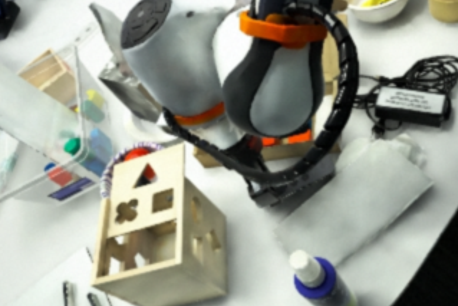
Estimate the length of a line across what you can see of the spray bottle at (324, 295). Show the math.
Real span ≈ 4.6 cm
Edge pixels: (313, 305), (343, 280)
Span in pixels = sqrt((343 - 313)^2 + (305 - 280)^2) = 39 px
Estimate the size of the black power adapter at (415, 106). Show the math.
Real span ≈ 13.3 cm
Edge pixels: (367, 98), (450, 112)
Span in pixels = sqrt((450 - 367)^2 + (112 - 98)^2) = 84 px
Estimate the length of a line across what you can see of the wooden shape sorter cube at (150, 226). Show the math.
Real span ≈ 19.6 cm
Edge pixels: (97, 226), (226, 226)
Span in pixels = 226 - 97 = 129 px
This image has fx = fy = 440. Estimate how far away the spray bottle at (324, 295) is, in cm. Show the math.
Depth = focal length * real span / span in pixels = 440 * 4.6 / 39 = 51.9 cm
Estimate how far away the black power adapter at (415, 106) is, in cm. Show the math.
Depth = focal length * real span / span in pixels = 440 * 13.3 / 84 = 69.7 cm
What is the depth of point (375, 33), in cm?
85.2
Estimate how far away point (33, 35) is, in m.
1.27
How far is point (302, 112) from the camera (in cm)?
42.0
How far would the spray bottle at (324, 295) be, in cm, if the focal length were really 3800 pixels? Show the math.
Depth = focal length * real span / span in pixels = 3800 * 4.6 / 39 = 448.2 cm
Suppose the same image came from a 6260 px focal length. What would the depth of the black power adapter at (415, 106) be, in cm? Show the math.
Depth = focal length * real span / span in pixels = 6260 * 13.3 / 84 = 991.2 cm
